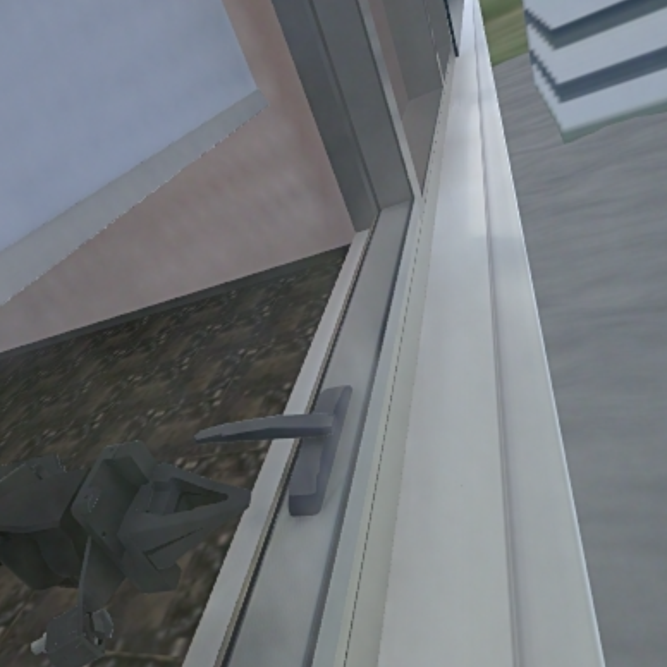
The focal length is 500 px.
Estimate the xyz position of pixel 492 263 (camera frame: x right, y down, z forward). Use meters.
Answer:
(0.301, -0.125, 1.001)

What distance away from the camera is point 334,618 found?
354 mm

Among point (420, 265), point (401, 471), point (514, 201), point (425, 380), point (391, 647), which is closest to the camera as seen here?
point (391, 647)

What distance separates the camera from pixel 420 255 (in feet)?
3.249

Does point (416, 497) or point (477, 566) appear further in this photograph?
point (416, 497)

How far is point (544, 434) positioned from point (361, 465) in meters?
0.264

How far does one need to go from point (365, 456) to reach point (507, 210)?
88.7cm

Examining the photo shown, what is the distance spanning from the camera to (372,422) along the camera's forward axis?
1.724ft

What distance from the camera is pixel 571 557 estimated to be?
46.9 centimetres

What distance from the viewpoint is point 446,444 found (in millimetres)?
625

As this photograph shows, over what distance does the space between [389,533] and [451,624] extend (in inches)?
4.25

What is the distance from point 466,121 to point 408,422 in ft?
5.204

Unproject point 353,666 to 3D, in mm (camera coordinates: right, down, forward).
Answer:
(17, 266, 372)

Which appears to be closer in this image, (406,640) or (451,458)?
(406,640)

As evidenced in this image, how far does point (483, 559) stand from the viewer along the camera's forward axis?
483mm

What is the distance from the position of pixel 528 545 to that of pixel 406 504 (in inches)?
5.17

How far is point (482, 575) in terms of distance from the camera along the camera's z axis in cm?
46.9

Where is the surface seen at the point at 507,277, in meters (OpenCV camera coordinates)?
(0.312, -0.094, 0.945)

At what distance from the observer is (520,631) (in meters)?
0.419

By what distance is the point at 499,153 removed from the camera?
1.554m

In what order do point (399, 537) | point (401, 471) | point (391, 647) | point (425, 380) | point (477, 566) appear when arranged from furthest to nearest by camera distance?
point (425, 380)
point (401, 471)
point (399, 537)
point (477, 566)
point (391, 647)

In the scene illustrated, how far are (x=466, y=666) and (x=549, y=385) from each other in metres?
0.389

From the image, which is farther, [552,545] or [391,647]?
[552,545]
